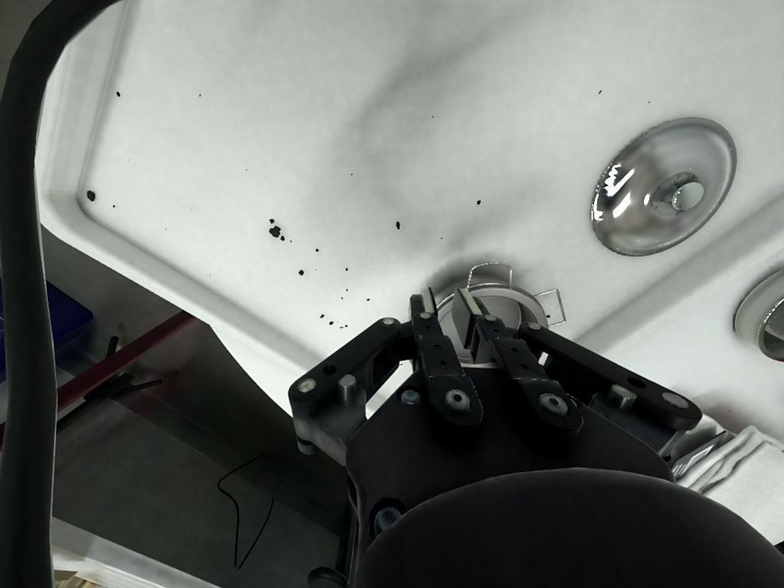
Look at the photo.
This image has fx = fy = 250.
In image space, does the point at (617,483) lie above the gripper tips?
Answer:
No.
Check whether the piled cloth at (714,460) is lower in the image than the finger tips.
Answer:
Yes.
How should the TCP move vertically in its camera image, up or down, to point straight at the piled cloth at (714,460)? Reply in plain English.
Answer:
It has to go down to point at the piled cloth at (714,460).
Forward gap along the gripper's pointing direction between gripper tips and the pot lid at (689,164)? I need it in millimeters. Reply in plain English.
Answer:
About 47 millimeters.
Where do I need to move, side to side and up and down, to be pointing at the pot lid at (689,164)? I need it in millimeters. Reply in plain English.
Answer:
Slide 169 millimeters right and 83 millimeters up.
